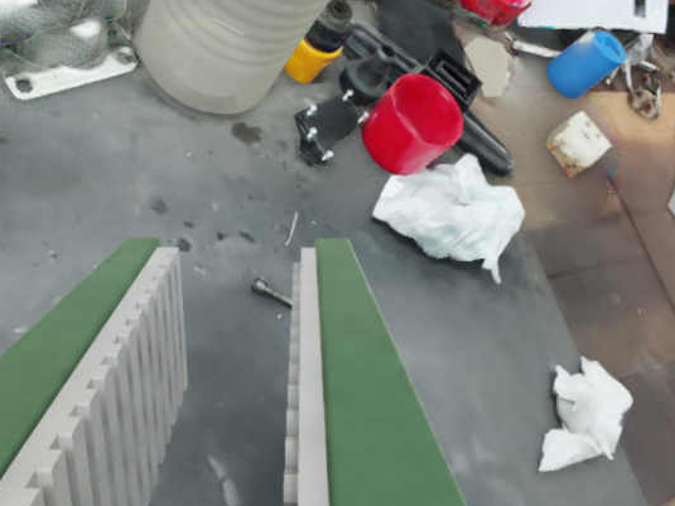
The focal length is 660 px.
(1) What's the depth to the crumpled white paper near <440, 220>? Roughly is fine. Say it as you would aloud.
Solution: thirty-seven centimetres
(2) Okay, how far behind the black cover plate near <321, 123> does the blue cap near <562, 73> sit? Roughly is fine. Say it as you would aloud.
Solution: fourteen centimetres
(3) From where this photo was taken, how far away is pixel <95, 432>? Roughly is fine. Say it as you would aloud.
Solution: five centimetres
(4) Depth reading at pixel <384, 481>? Roughly is fine. Say it as you would aloud.
Solution: four centimetres
(5) When you look at this photo, can you tell me which of the two, pixel <305, 164> or pixel <72, 216>, is positioned farther away from the camera that took it?
Solution: pixel <305, 164>
(6) What's the length of the vector from the black cover plate near <321, 123> to the crumpled white paper near <440, 220>? Roughly is fine. Say it as you would aloud.
Solution: ten centimetres
(7) What distance separates pixel <336, 229> from the camera? Roughly is fine. Say it as you would aloud.
Solution: thirty-eight centimetres
